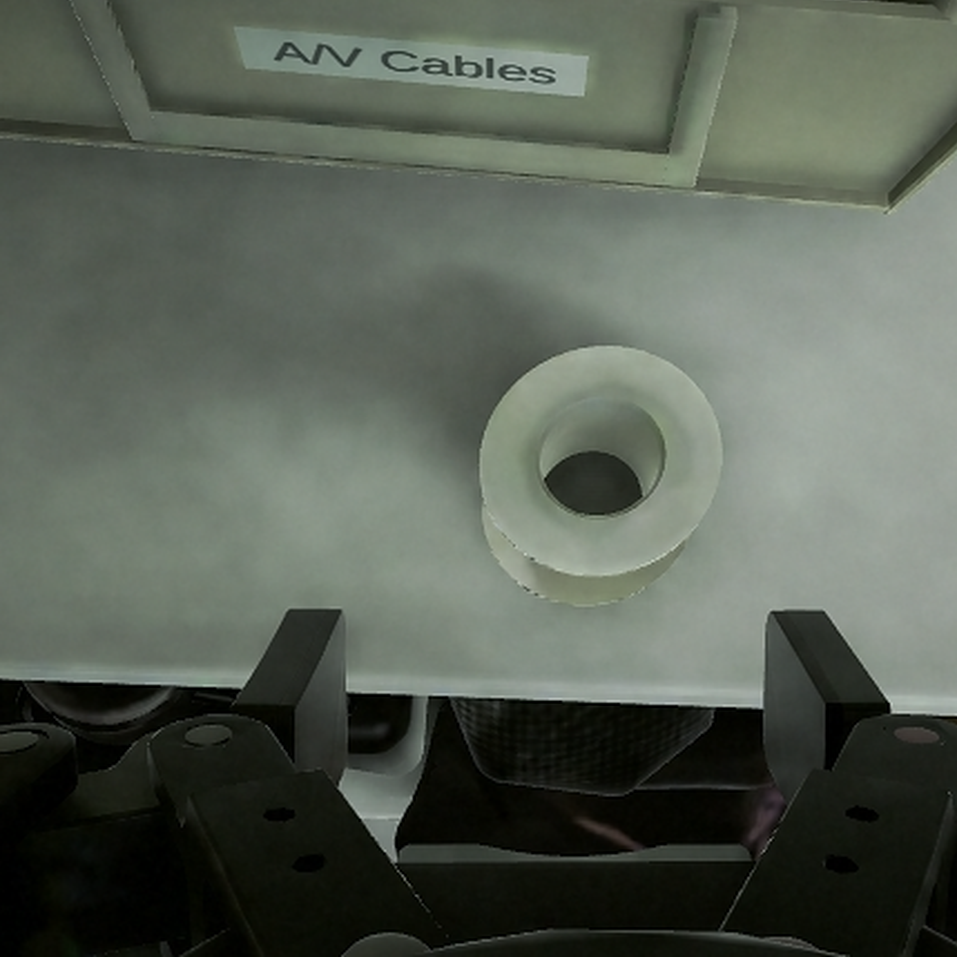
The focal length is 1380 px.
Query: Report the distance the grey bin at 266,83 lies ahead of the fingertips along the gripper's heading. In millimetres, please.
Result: Roughly 70 mm.
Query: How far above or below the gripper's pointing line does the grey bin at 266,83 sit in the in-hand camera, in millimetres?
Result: Just 81 mm up.
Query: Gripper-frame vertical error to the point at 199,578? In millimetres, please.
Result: The up/down move of the end effector in its own frame that lines it up with the point at 199,578 is 13 mm down.
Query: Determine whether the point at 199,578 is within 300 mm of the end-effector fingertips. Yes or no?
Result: yes
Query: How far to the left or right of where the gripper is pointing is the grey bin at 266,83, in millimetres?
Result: Roughly 49 mm to the left for the grey bin at 266,83.
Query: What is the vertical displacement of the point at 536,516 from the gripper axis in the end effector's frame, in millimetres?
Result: It's 6 mm up.
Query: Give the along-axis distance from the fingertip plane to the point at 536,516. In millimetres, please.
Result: That'd be 53 mm.
